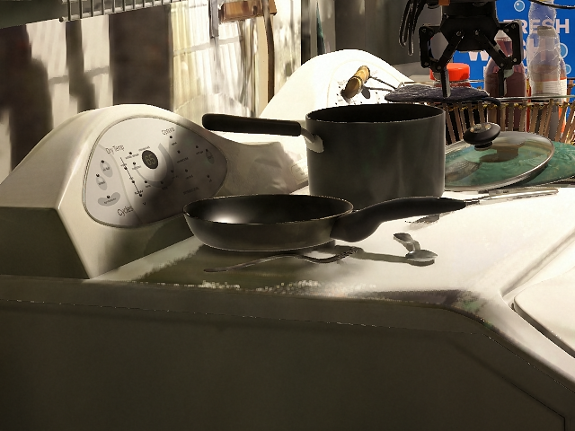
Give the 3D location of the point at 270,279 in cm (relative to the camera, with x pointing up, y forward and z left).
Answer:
(-6.8, 163.3, 1.8)

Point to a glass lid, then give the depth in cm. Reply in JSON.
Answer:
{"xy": [479, 146], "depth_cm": 215.8}

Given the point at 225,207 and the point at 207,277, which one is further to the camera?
the point at 225,207

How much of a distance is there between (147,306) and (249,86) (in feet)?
4.46

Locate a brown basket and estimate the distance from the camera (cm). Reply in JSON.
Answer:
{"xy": [569, 136], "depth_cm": 233.8}

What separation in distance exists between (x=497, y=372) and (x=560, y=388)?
0.06 metres

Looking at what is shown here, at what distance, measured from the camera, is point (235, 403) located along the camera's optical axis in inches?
63.66

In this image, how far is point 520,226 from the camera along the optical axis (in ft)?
6.12

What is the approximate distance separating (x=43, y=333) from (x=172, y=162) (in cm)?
32.1

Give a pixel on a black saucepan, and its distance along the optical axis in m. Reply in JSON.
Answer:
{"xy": [378, 147], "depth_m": 1.967}

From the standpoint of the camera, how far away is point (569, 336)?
61.07 inches

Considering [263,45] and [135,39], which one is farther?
[263,45]

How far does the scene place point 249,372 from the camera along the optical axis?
1603 mm

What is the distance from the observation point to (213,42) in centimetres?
279.8

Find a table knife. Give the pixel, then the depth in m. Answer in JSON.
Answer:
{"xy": [533, 193], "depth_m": 2.049}

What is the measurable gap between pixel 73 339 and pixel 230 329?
0.19m

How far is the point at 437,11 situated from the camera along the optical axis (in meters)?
3.19

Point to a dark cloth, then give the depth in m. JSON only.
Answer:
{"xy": [412, 92], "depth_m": 2.345}

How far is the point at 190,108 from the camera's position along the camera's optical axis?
8.897ft

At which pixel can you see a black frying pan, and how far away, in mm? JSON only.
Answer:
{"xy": [290, 218], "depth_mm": 1918}

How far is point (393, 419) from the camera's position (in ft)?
5.08

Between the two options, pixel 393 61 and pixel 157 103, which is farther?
pixel 393 61

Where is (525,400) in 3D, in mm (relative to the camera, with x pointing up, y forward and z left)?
(-179, 1488, -229)
